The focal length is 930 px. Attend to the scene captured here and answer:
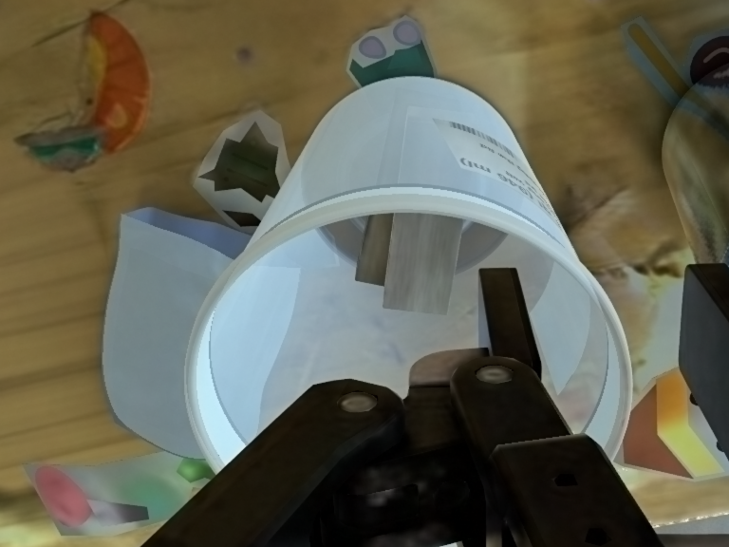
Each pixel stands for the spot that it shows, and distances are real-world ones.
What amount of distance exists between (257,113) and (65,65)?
0.072 meters

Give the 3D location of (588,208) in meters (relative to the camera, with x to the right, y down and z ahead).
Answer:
(0.087, -0.025, 0.358)

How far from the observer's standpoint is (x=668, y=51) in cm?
32.5

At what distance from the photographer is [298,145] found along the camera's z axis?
352mm

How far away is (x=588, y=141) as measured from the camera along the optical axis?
34.4 centimetres

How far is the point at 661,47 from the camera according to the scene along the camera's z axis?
1.065ft

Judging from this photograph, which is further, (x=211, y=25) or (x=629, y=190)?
(x=629, y=190)

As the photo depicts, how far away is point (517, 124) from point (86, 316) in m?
0.197

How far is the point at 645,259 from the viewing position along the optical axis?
1.205 ft

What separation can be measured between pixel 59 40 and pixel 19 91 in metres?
0.027

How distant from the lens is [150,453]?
0.431m

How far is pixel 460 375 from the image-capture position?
0.123 meters

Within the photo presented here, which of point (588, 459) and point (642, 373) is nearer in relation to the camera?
point (588, 459)

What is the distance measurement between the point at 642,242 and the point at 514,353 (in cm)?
24.8

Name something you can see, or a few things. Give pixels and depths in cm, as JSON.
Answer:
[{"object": "wooden block", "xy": [436, 255], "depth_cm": 33.4}]

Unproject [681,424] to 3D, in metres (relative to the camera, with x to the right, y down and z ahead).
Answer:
(0.140, 0.066, 0.406)

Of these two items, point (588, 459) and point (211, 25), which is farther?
point (211, 25)

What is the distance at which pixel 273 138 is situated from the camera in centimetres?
35.1
